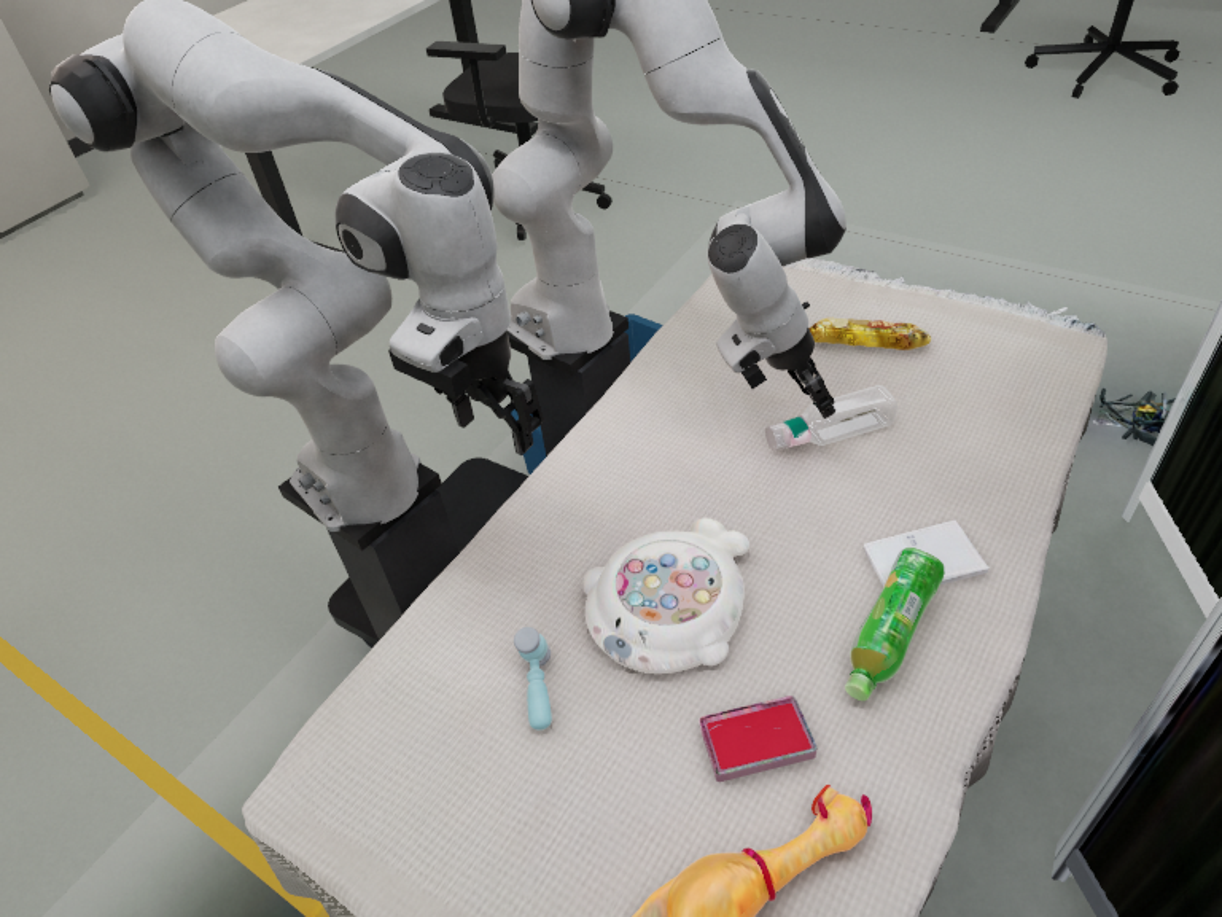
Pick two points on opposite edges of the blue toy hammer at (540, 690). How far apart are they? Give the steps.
True size ≈ 12.5 cm
Opposite edges: (528, 627), (547, 727)
Apparent size = sqrt((547 - 528)^2 + (727 - 627)^2) = 102 px
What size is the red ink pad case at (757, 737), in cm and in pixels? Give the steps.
True size ≈ 12.6 cm
Opposite edges: (706, 750), (807, 725)
Apparent size = sqrt((807 - 706)^2 + (750 - 725)^2) = 104 px
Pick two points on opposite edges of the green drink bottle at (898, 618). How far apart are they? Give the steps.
True size ≈ 5.8 cm
Opposite edges: (873, 606), (916, 628)
Apparent size = sqrt((916 - 873)^2 + (628 - 606)^2) = 48 px
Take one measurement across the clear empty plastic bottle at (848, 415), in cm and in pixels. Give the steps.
True size ≈ 18.0 cm
Opposite edges: (789, 433), (895, 401)
Apparent size = sqrt((895 - 789)^2 + (433 - 401)^2) = 111 px
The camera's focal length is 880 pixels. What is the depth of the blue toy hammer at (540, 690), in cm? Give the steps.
Depth = focal length * true size / apparent size = 880 * 12.5 / 102 = 107.8 cm
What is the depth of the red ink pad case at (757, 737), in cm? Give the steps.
Depth = focal length * true size / apparent size = 880 * 12.6 / 104 = 106.6 cm
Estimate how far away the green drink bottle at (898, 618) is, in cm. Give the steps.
Depth = focal length * true size / apparent size = 880 * 5.8 / 48 = 106.3 cm
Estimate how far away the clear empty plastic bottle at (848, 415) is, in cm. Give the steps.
Depth = focal length * true size / apparent size = 880 * 18.0 / 111 = 142.7 cm
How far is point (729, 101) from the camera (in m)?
1.12
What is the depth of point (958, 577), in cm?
121.0
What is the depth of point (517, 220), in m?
1.39
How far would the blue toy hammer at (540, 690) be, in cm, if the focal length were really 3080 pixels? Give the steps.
Depth = focal length * true size / apparent size = 3080 * 12.5 / 102 = 377.5 cm
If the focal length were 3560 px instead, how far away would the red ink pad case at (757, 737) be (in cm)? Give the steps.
Depth = focal length * true size / apparent size = 3560 * 12.6 / 104 = 431.3 cm
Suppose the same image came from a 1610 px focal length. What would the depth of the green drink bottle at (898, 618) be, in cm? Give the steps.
Depth = focal length * true size / apparent size = 1610 * 5.8 / 48 = 194.5 cm
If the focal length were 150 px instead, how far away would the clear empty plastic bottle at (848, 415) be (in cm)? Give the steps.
Depth = focal length * true size / apparent size = 150 * 18.0 / 111 = 24.3 cm
